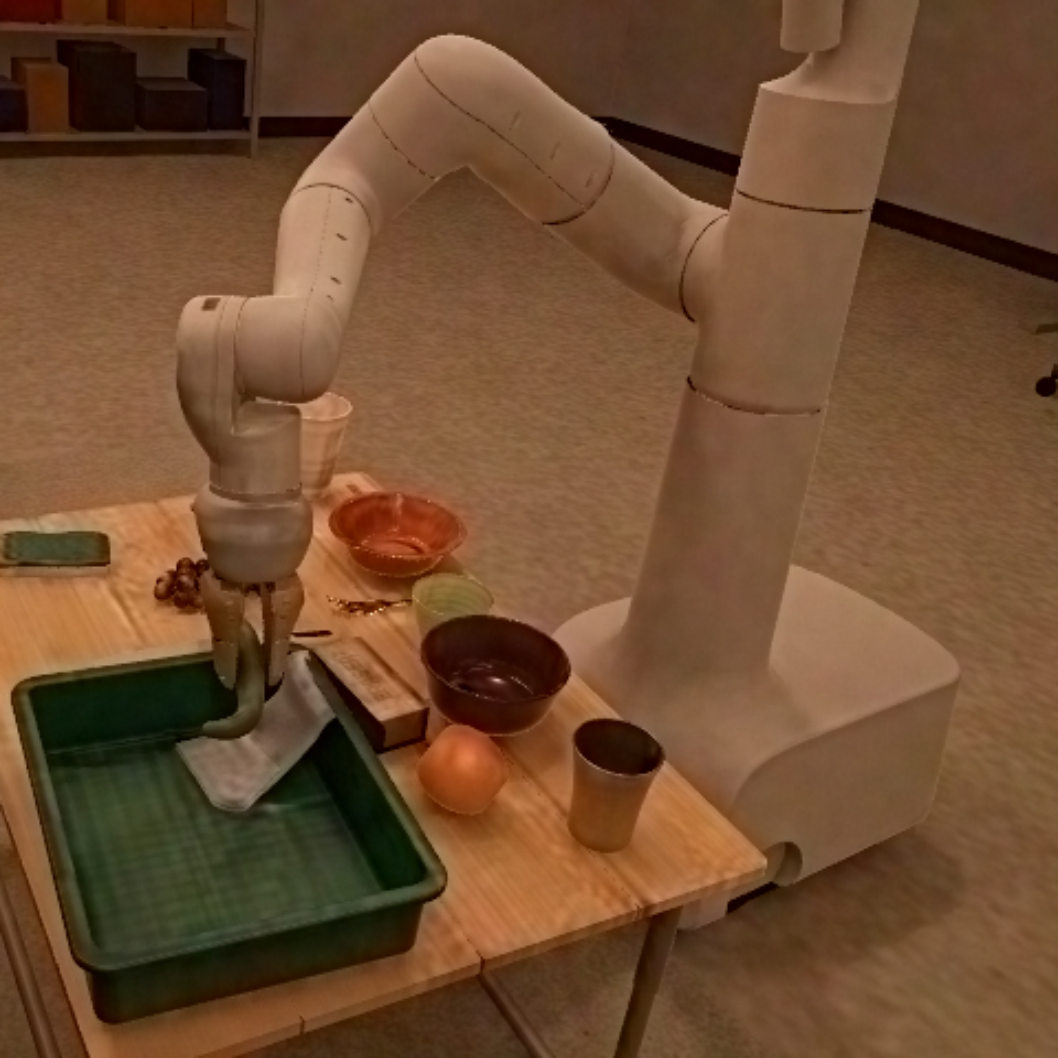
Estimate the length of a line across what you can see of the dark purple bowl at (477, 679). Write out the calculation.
True span ~ 13.8 cm
Opposite edges: (425, 675), (570, 675)
Span in the image = 570 - 425 = 145 px
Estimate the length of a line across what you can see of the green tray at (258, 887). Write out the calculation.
True span ~ 27.1 cm
Opposite edges: (48, 857), (390, 775)
Span in the image = sqrt((390 - 48)**2 + (857 - 775)**2) = 352 px
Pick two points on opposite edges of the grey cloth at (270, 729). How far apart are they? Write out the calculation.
True span ~ 12.9 cm
Opposite edges: (200, 785), (319, 691)
Span in the image = sqrt((319 - 200)**2 + (785 - 691)**2) = 152 px
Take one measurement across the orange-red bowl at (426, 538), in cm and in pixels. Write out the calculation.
True span ~ 15.7 cm
Opposite edges: (333, 533), (466, 533)
Span in the image = 466 - 333 = 133 px
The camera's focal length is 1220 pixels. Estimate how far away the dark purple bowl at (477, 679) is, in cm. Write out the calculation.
Distance from the camera = focal length * true span / span in the image = 1220 * 13.8 / 145 = 116.1 cm
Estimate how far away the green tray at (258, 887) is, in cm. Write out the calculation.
Distance from the camera = focal length * true span / span in the image = 1220 * 27.1 / 352 = 93.9 cm
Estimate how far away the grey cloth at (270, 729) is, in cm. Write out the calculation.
Distance from the camera = focal length * true span / span in the image = 1220 * 12.9 / 152 = 103.5 cm
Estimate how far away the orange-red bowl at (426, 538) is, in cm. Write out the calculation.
Distance from the camera = focal length * true span / span in the image = 1220 * 15.7 / 133 = 144.0 cm
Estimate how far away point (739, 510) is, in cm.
137.0
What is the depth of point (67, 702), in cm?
106.6
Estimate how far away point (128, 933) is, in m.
0.910
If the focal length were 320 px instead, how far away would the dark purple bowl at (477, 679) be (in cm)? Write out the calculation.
Distance from the camera = focal length * true span / span in the image = 320 * 13.8 / 145 = 30.5 cm
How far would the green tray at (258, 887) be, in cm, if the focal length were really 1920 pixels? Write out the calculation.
Distance from the camera = focal length * true span / span in the image = 1920 * 27.1 / 352 = 147.8 cm
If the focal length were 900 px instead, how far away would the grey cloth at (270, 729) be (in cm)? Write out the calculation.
Distance from the camera = focal length * true span / span in the image = 900 * 12.9 / 152 = 76.4 cm
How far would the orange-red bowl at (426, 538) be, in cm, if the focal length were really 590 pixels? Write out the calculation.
Distance from the camera = focal length * true span / span in the image = 590 * 15.7 / 133 = 69.6 cm
